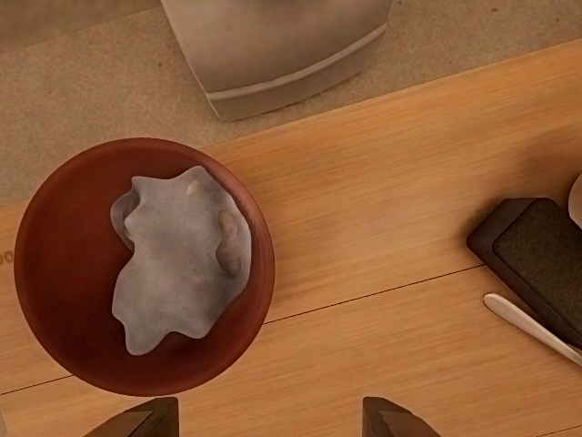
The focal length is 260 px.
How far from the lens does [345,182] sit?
0.649ft

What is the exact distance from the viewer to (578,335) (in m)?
0.17

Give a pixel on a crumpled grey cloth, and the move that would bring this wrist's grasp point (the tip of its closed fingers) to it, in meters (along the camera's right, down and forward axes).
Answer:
[189,295], offset (-0.047, -0.024, 0.054)

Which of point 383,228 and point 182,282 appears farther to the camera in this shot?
point 383,228

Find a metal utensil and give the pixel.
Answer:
(527, 324)

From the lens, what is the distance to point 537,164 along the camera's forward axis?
7.72 inches

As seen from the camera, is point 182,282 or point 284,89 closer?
point 182,282

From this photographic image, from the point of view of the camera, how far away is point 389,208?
7.82 inches

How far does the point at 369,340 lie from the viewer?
0.20 metres

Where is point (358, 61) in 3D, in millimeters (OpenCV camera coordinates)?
(142, -328, 545)

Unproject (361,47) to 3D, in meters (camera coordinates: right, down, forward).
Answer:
(0.133, -0.322, 0.492)

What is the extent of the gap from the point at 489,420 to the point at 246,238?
0.24 meters

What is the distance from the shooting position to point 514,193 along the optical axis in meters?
0.20

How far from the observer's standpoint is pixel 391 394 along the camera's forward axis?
20.6cm

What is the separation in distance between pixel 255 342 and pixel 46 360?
16.6cm

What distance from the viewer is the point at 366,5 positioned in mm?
406

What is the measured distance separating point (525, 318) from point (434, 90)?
0.18 m

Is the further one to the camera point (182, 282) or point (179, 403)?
point (179, 403)

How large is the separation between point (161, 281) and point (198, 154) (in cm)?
7.2
